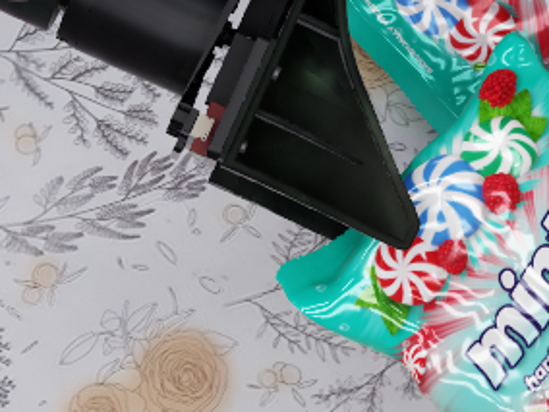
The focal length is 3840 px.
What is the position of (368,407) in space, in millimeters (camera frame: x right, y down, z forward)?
(42, 91, 1739)

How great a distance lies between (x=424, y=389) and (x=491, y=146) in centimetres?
9.6

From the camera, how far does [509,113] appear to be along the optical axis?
1.454 meters

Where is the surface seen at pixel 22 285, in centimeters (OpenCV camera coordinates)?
(-11.5, 3.6, 175.0)

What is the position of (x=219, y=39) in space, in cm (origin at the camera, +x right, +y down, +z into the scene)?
(-2.1, -6.4, 148.0)

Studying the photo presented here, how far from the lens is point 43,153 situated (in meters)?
1.755

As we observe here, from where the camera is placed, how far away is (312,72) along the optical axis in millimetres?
1434

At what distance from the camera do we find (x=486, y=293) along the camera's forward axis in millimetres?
1454

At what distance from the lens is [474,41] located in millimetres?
1735

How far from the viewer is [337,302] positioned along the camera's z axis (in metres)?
1.452

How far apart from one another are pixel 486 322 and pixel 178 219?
322mm

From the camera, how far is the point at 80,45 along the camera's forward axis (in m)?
1.473

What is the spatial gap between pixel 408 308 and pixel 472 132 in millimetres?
71

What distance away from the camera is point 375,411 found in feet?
5.704

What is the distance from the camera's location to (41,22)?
1.472 m
